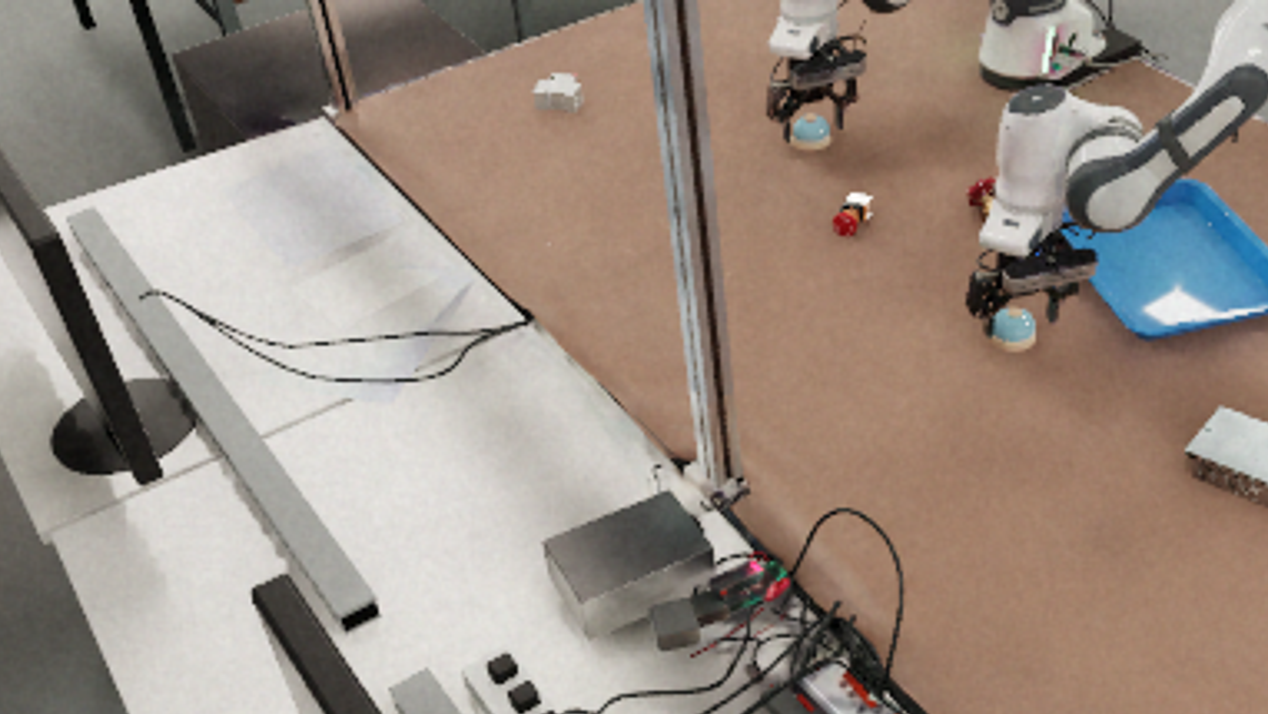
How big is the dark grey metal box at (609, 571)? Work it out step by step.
Real size: about 18.6 cm
Opposite edges: (557, 594), (703, 531)
Size in pixels = sqrt((703 - 557)^2 + (594 - 531)^2) = 159 px
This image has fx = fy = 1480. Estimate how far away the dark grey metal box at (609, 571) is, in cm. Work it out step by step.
Distance = focal length * real size / size in pixels = 1480 * 18.6 / 159 = 173.1 cm
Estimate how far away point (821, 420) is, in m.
1.94
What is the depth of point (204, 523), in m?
1.89
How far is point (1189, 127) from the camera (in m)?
1.71
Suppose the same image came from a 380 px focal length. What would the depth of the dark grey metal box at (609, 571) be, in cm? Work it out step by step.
Distance = focal length * real size / size in pixels = 380 * 18.6 / 159 = 44.5 cm
